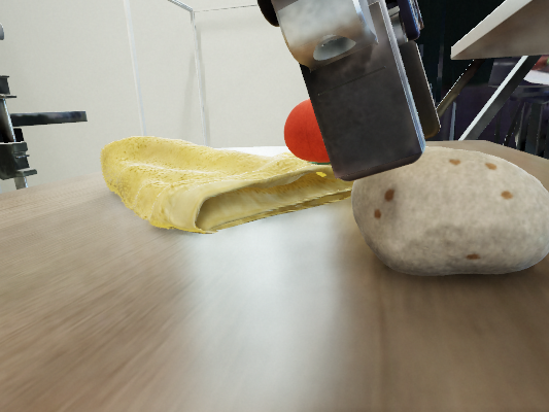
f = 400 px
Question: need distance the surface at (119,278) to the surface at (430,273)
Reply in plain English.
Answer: Around 10.2 centimetres, point to point.

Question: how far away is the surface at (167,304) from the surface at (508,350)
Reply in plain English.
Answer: approx 8.7 centimetres

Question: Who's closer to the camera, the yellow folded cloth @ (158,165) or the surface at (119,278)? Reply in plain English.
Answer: The surface at (119,278) is nearer.

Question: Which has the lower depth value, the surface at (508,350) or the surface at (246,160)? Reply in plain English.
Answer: The surface at (508,350) is closer to the camera.

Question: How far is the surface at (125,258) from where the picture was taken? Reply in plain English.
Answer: 15.7 centimetres or so.

